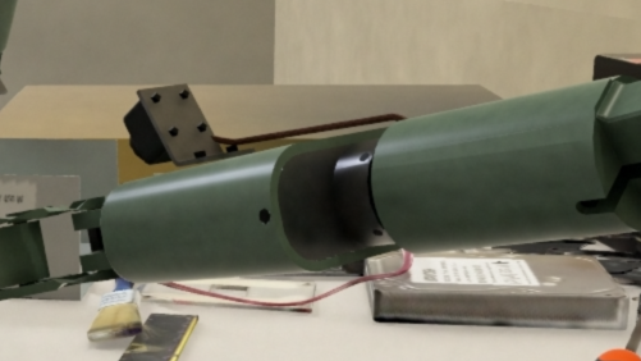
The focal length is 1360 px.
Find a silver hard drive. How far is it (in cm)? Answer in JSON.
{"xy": [580, 279], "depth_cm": 82.5}
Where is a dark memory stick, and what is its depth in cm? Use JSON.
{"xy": [156, 344], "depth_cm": 76.2}
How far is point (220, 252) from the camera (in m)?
0.473
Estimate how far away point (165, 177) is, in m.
0.502
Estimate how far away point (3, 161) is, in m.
1.005
